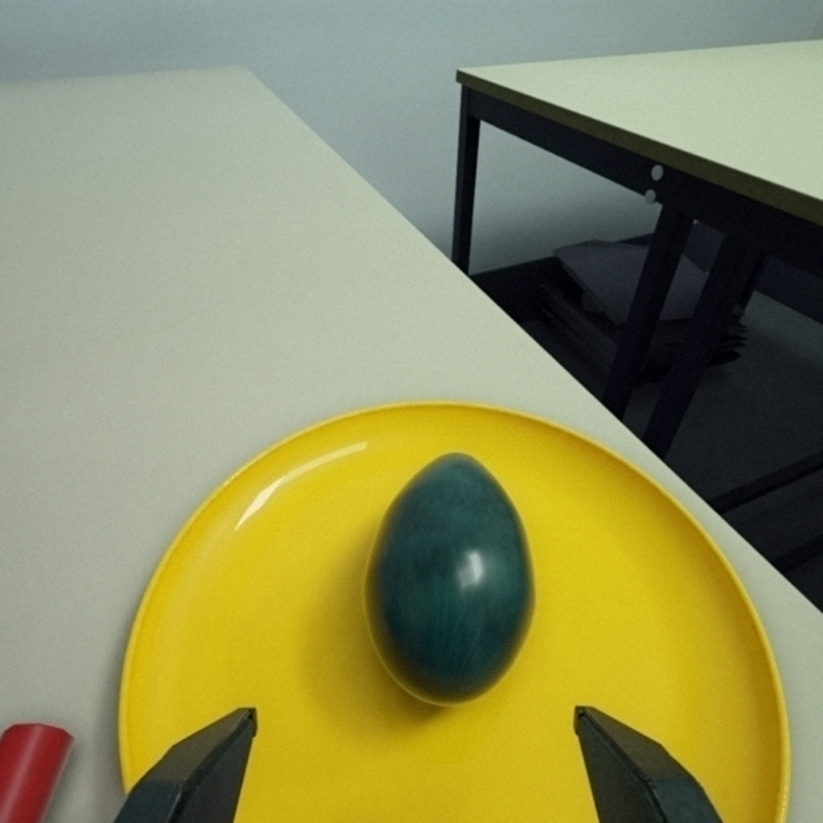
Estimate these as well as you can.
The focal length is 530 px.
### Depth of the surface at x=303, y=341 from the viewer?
32.9 centimetres

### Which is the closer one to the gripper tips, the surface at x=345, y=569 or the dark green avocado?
the dark green avocado

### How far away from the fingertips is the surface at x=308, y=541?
11.6 centimetres

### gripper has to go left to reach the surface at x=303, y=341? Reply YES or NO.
YES

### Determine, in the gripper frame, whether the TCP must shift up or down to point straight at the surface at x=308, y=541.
down

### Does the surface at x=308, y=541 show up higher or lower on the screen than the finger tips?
higher

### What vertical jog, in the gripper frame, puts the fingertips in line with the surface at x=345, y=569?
2.1 centimetres down

